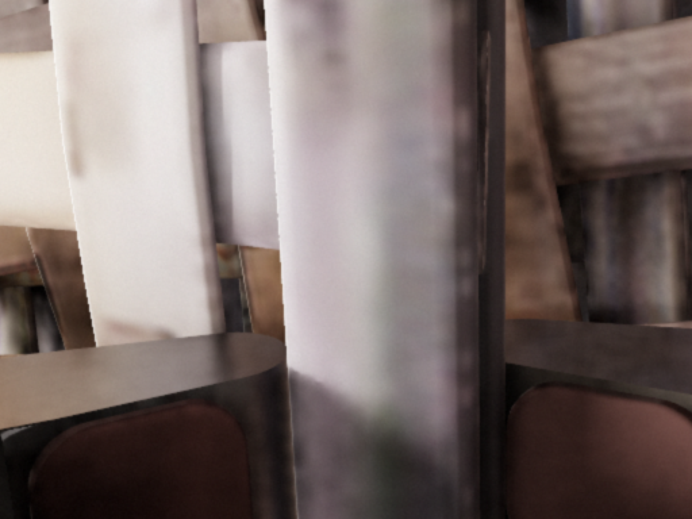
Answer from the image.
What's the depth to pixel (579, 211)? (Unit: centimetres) 23.6 centimetres from the camera.
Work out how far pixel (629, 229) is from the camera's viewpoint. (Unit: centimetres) Its depth is about 22.4 centimetres.
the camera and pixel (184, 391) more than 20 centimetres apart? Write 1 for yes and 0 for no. 0
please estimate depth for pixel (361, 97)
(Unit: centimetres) Roughly 12.1 centimetres.
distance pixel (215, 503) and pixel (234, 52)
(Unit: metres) 0.070 metres
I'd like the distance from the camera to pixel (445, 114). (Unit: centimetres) Looks like 11.5 centimetres.
